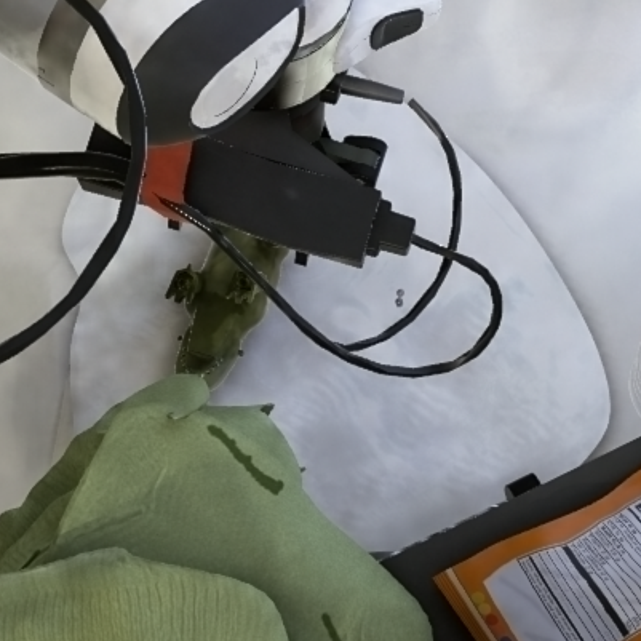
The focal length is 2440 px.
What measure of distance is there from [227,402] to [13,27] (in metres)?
0.330

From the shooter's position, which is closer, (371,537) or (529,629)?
(529,629)

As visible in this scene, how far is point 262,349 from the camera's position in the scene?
1340 millimetres

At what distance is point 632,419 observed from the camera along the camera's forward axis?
4.382ft

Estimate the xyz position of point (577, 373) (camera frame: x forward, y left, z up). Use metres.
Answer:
(1.336, -0.141, -0.029)

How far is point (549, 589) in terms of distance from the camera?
3.516 ft

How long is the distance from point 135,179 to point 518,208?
525 millimetres

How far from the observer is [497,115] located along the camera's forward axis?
1.398 meters

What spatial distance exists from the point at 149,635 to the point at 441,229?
0.422 meters

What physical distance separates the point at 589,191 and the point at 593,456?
0.515 ft

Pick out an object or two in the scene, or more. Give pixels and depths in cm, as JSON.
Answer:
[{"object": "green towel", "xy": [139, 555], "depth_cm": 106.6}]

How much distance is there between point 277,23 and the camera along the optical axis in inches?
41.04

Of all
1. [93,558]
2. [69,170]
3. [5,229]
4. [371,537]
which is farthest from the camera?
[5,229]

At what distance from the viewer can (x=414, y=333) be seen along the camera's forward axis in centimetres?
134.8

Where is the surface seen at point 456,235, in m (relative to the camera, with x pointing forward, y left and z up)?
(1.200, -0.067, 0.042)

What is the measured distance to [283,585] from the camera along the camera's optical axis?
1057 millimetres

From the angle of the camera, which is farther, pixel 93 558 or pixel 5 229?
pixel 5 229

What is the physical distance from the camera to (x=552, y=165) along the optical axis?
1.387 meters
